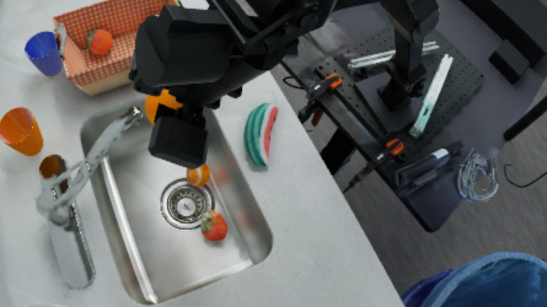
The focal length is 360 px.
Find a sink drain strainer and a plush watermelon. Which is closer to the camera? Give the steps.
Sink drain strainer: at (183, 210), depth ≈ 76.9 cm
Plush watermelon: at (266, 117), depth ≈ 65.4 cm
Comparison: 65.4 < 76.9
Closer to the camera: plush watermelon
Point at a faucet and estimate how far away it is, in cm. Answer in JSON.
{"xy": [66, 256], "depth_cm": 51.0}
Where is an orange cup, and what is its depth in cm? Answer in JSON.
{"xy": [25, 141], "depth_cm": 55.3}
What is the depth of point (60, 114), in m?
0.670
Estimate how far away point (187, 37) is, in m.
0.268
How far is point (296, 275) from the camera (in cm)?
54.6
